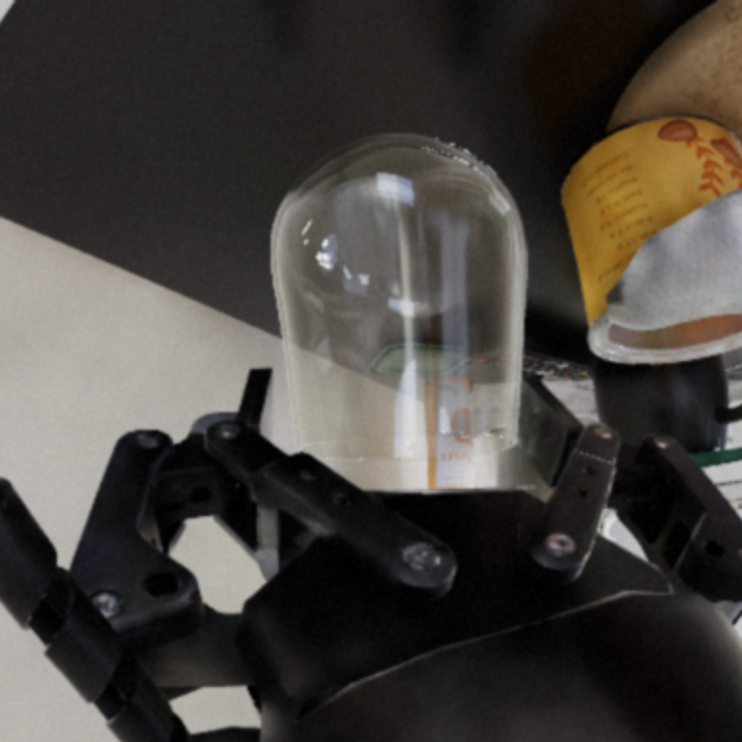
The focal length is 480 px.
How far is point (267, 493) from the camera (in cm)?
9.2
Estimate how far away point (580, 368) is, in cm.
35.5
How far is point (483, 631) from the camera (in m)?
0.064
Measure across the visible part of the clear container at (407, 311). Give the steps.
Actual size ≈ 7.5 cm
Edges: (277, 296), (525, 296)
Size in pixels = 525 - 277 = 248 px
